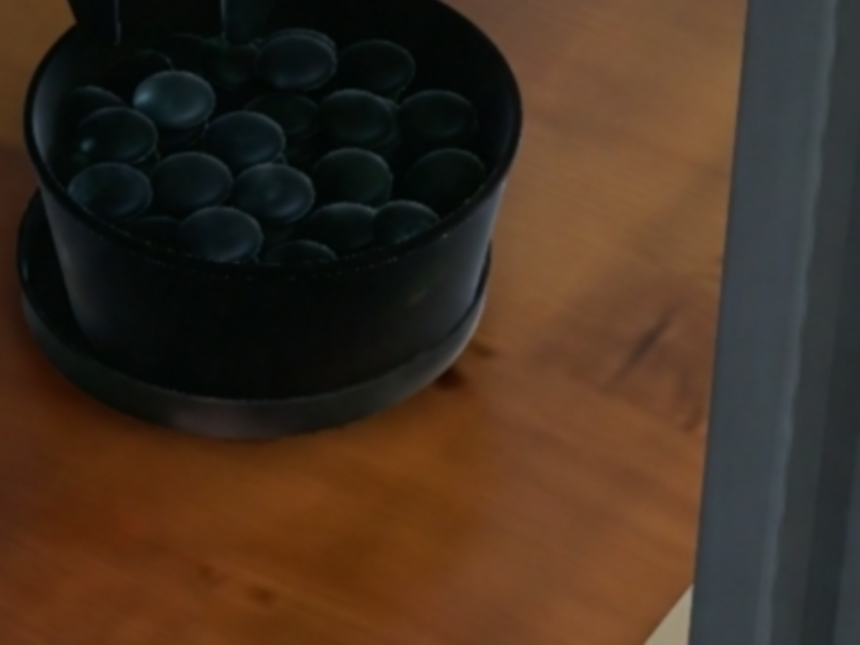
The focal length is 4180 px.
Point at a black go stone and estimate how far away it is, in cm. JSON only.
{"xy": [183, 110], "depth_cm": 107.1}
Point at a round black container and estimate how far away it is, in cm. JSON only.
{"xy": [378, 393], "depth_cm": 105.2}
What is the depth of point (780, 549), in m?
0.51
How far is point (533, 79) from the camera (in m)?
1.17
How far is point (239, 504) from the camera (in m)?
1.03
